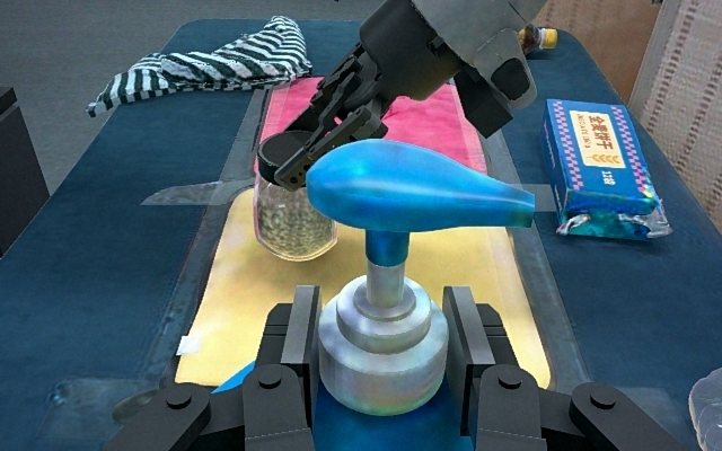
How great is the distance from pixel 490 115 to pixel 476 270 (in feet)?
0.582

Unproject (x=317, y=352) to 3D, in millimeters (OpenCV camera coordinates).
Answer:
(-12, 34, 158)

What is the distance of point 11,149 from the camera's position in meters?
0.805

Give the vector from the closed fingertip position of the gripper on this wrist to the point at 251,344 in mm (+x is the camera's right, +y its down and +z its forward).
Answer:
(-95, 68, 311)

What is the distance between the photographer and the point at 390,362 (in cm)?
15.1

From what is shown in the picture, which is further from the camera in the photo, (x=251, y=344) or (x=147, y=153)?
(x=147, y=153)

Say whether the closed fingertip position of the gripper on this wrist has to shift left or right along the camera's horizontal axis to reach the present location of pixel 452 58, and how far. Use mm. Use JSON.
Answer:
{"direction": "right", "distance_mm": 58}

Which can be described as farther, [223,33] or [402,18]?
[223,33]

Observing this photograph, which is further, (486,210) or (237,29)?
(237,29)

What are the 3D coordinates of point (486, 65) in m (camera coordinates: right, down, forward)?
(0.089, -0.112, 0.419)

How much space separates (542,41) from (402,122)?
35.3 cm

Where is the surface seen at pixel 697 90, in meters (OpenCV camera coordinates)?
(0.522, -0.209, 0.922)

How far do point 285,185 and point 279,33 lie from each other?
1.858 ft

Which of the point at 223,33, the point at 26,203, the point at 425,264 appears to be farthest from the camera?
the point at 223,33

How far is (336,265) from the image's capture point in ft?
1.837

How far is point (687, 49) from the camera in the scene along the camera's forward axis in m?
0.912

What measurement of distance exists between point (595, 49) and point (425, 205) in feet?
4.377

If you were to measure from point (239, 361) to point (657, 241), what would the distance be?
433 mm

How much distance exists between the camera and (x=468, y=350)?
14.0 cm

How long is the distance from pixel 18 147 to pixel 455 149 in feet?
1.952

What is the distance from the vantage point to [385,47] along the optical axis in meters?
0.417

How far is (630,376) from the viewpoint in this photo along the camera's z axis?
18.50 inches

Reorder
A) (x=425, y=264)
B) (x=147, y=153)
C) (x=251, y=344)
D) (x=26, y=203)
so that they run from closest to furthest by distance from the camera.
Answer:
(x=251, y=344), (x=425, y=264), (x=147, y=153), (x=26, y=203)

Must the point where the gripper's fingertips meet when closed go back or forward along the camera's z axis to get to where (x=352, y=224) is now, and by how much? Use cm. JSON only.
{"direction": "back", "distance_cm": 4.0}

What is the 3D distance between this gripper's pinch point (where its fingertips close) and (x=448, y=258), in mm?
412

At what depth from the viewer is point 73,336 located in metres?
0.486

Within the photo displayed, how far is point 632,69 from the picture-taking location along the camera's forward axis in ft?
4.567
